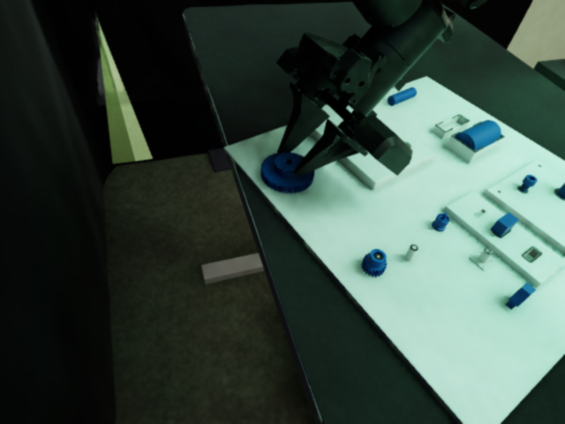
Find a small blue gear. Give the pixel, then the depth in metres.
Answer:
(372, 268), 0.354 metres

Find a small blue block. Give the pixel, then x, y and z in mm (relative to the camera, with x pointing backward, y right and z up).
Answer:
(516, 299), at (-340, 210, -78)

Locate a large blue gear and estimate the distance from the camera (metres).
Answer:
[284,180], 0.422 metres

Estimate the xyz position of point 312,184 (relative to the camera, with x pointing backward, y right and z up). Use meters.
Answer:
(-0.438, 0.035, 0.032)

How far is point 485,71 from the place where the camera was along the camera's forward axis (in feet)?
2.21

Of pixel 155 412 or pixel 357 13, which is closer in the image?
pixel 357 13

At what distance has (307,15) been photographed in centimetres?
77.3

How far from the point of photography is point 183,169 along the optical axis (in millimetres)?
1693

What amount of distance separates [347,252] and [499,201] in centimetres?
20.1

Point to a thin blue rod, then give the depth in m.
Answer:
(397, 100), 0.554 m

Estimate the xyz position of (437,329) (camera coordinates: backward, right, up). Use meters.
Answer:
(-0.330, 0.135, -0.103)

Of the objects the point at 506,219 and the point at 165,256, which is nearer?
the point at 506,219

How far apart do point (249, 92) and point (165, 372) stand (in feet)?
2.97

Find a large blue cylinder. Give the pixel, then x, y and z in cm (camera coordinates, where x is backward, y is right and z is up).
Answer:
[476, 135], at (-47.4, 24.3, 9.6)

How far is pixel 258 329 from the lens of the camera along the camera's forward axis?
1.23m

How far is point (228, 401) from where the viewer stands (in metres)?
1.08

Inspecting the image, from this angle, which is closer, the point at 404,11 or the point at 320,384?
the point at 320,384

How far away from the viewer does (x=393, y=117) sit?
0.54m

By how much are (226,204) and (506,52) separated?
1110mm

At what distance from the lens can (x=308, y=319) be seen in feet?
1.09

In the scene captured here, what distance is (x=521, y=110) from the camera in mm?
595

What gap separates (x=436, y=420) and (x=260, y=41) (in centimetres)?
62.6
